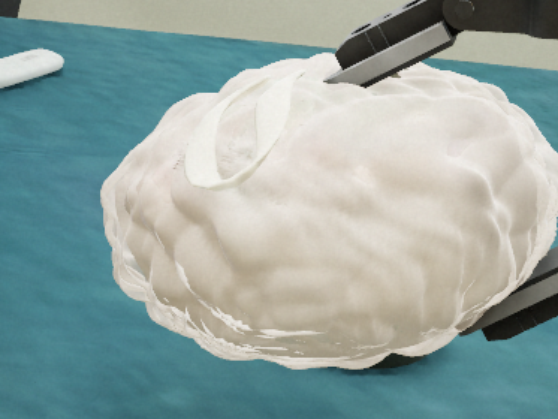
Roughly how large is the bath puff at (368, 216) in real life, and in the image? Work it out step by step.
Actual span ≈ 12.6 cm
Edges: (100, 191), (556, 234)
Span in pixels = sqrt((556 - 100)^2 + (234 - 191)^2) = 458 px
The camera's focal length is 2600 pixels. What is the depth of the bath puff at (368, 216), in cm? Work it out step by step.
Distance = focal length * actual span / span in pixels = 2600 * 12.6 / 458 = 71.5 cm
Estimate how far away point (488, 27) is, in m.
0.695
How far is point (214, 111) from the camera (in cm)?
69.2
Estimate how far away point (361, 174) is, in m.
0.677
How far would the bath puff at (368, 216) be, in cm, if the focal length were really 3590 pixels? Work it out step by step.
Distance = focal length * actual span / span in pixels = 3590 * 12.6 / 458 = 98.8 cm
